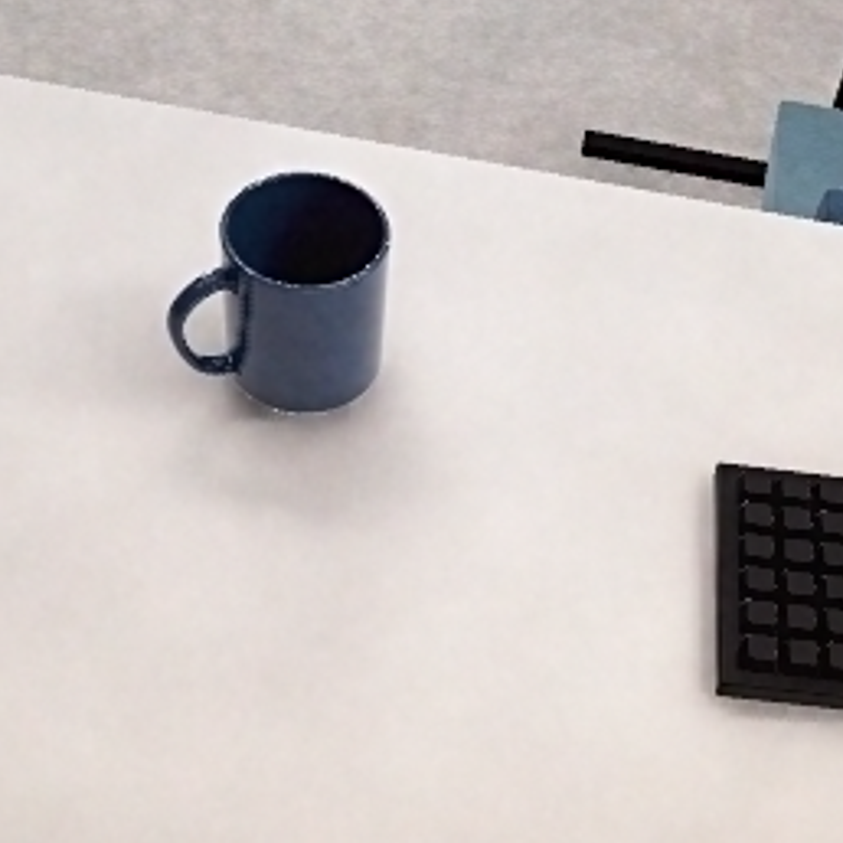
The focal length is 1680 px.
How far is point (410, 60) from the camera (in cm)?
213.3
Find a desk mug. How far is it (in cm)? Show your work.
Location: (285, 233)
Opposite edges: (247, 394), (352, 183)
Span in the image = sqrt((352 - 247)^2 + (394 - 183)^2) = 236 px
Real span ≈ 11.7 cm
Distance from the camera = focal length * real span / span in the image = 1680 * 11.7 / 236 = 83.3 cm
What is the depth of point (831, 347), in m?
0.92
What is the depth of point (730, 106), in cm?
215.9
